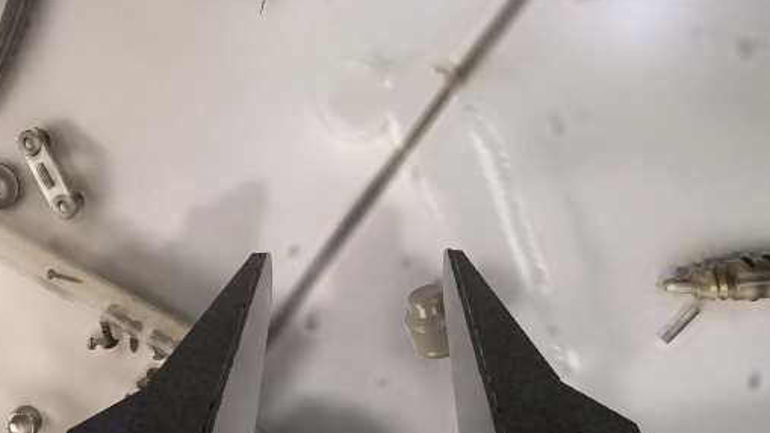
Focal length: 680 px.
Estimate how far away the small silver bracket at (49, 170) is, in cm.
16.0
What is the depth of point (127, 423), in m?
0.056
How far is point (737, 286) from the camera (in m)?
0.137
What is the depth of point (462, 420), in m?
0.073
